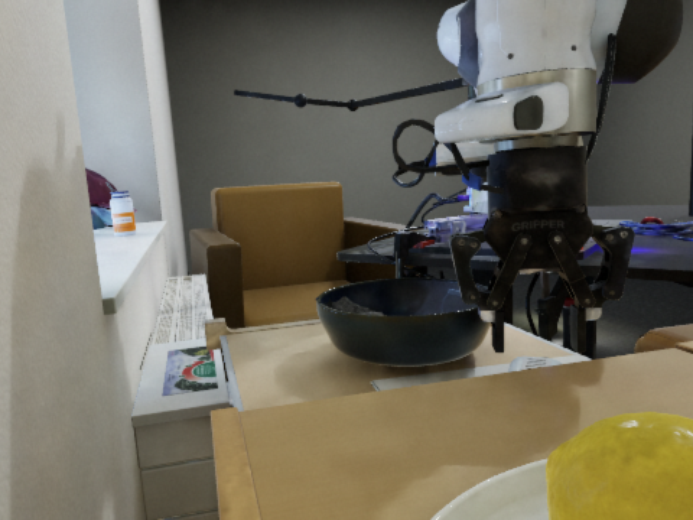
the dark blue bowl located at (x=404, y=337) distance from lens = 485 mm
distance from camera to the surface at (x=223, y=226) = 2141 mm
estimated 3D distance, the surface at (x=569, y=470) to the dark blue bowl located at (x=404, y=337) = 310 mm
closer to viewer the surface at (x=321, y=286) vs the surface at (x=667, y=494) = The surface at (x=667, y=494)
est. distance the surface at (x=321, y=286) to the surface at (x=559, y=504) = 2063 mm
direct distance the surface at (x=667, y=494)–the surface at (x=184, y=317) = 1066 mm
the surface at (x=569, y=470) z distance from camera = 176 mm
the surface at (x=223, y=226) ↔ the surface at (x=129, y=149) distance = 577 mm
